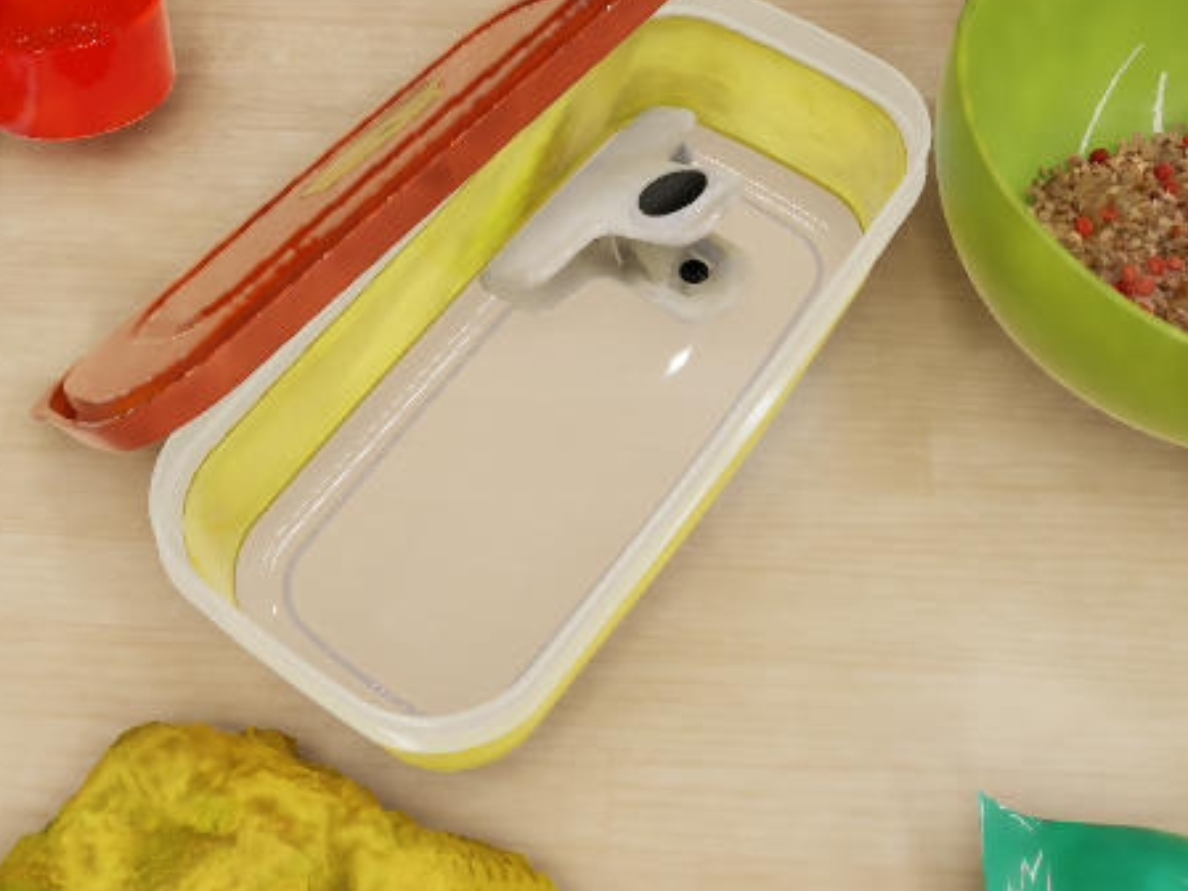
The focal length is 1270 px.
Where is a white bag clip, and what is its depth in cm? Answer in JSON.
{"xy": [653, 205], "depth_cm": 37.3}
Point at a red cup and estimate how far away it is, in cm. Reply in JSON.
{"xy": [22, 41], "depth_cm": 46.6}
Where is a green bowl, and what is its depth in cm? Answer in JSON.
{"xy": [1104, 3], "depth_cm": 41.4}
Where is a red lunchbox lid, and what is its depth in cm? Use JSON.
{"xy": [502, 80], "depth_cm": 35.1}
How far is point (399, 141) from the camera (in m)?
0.36
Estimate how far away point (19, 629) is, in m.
0.36
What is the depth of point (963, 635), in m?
0.35
